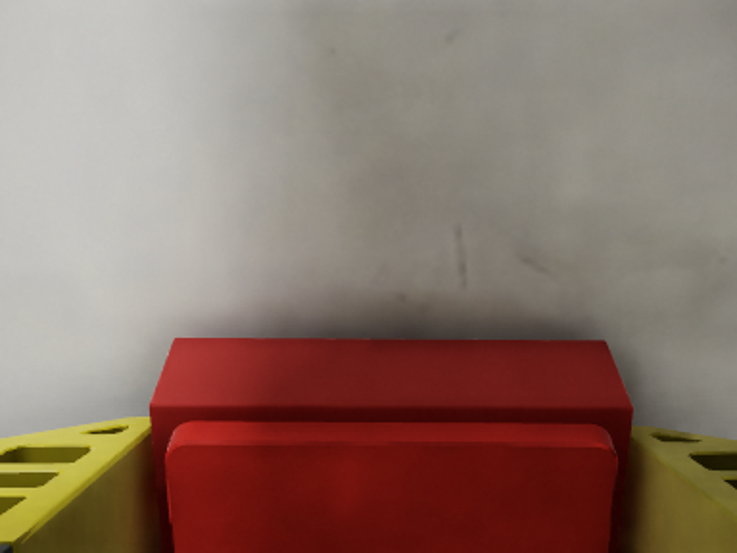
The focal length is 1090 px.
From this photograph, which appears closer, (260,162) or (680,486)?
(680,486)

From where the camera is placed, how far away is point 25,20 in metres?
0.143

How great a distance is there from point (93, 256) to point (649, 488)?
3.25 inches

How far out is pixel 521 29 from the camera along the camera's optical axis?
0.467 feet

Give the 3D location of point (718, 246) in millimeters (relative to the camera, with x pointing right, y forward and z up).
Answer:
(50, 154, 4)

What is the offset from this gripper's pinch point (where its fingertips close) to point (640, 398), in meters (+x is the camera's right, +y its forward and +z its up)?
(0.038, 0.000, 0.007)

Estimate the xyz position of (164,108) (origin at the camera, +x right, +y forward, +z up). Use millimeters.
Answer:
(-28, 147, 23)

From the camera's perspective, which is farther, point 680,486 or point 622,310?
point 622,310

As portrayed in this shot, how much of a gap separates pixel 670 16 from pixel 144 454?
0.294 feet

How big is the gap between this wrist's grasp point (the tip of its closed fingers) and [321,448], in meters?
0.027

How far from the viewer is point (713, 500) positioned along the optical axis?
113 mm

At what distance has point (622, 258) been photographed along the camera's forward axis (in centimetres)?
15.5

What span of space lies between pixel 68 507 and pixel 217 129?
0.189ft

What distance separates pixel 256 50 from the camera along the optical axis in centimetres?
14.4

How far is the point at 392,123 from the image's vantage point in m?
0.148

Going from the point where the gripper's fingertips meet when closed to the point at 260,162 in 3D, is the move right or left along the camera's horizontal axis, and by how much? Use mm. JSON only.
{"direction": "left", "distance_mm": 18}

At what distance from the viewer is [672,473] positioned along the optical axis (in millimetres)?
127

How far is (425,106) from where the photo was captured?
14.7 cm

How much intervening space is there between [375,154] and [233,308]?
31 mm

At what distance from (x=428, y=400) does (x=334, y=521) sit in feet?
0.066

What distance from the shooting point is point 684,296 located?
0.157 m

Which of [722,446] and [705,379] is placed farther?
[705,379]

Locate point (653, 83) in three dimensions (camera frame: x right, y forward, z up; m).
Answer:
(0.038, 0.145, 0.026)
